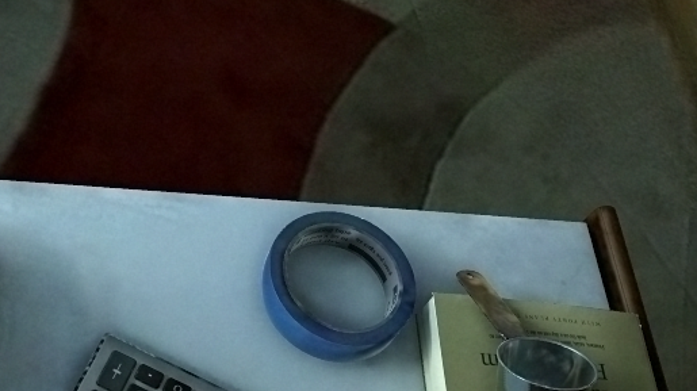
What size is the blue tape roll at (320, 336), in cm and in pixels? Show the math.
Actual size ≈ 9.4 cm
Opposite edges: (270, 247), (403, 327)
Size in the image = √((403 - 270)² + (327 - 247)²) = 155 px
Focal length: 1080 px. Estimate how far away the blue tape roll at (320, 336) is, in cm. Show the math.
Distance from the camera = focal length · actual size / size in the image = 1080 · 9.4 / 155 = 65.5 cm
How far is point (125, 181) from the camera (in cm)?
117.8
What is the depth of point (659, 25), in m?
1.494
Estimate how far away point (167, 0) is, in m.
1.329
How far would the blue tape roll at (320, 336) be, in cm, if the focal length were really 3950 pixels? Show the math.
Distance from the camera = focal length · actual size / size in the image = 3950 · 9.4 / 155 = 239.5 cm
